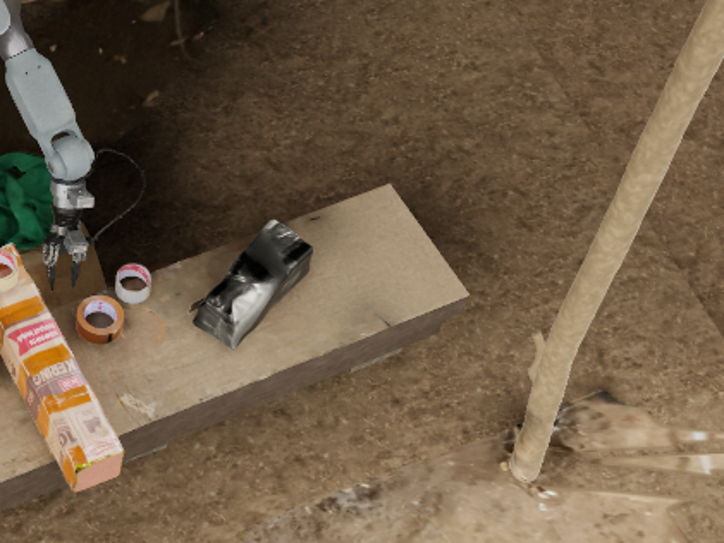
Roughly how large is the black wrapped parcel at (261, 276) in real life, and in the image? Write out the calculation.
Physical span ≈ 31.1 cm
Edges: (211, 334), (298, 235)
Span in the image = √((298 - 211)² + (334 - 235)²) = 132 px
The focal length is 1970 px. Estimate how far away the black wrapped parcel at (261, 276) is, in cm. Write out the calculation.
Depth = focal length × physical span / span in the image = 1970 × 31.1 / 132 = 464.1 cm
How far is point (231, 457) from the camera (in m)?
4.598
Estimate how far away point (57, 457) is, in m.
4.244
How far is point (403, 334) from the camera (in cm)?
460.9
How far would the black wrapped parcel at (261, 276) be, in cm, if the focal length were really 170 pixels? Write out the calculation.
Depth = focal length × physical span / span in the image = 170 × 31.1 / 132 = 40.1 cm
